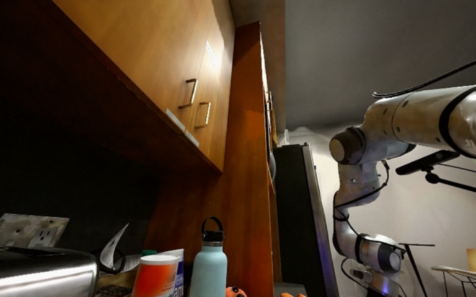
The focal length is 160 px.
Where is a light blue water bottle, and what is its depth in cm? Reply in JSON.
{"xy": [212, 281], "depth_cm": 30.7}
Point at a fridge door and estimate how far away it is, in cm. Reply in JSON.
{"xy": [324, 250], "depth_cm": 94.6}
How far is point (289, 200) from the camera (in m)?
1.127
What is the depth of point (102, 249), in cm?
38.4
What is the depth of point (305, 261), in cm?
94.6
